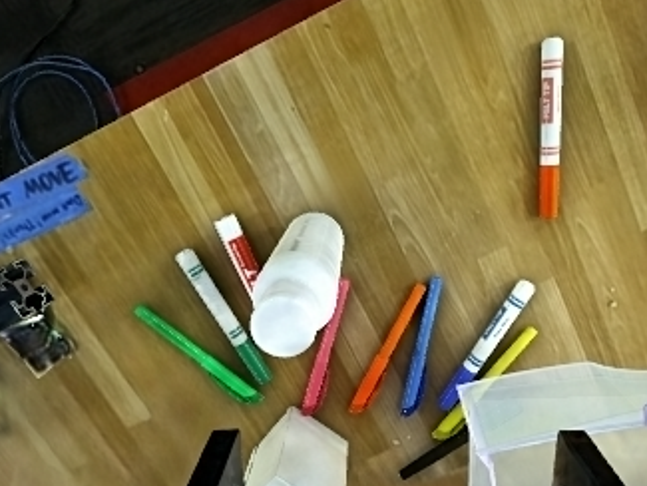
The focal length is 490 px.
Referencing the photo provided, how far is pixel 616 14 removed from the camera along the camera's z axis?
0.36 metres

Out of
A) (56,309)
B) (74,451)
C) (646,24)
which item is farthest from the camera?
(74,451)

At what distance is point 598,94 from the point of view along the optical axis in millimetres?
375

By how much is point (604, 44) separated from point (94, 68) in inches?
42.90

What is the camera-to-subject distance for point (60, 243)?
0.44 meters

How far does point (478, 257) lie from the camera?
1.366 feet

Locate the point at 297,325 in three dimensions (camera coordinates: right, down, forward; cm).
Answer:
(-1.2, 4.1, 24.9)

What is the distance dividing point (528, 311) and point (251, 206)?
258 mm

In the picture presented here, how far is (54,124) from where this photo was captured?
3.905 feet

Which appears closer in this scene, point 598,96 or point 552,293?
point 598,96

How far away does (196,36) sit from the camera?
111.5cm

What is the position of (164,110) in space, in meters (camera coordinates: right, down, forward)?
(-0.124, -0.105, 0.408)

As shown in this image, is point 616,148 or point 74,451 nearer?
point 616,148

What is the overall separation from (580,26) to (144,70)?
1.00m

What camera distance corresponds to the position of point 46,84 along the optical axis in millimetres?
1169

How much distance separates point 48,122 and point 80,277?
0.90 metres

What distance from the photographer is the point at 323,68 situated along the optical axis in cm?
38.9
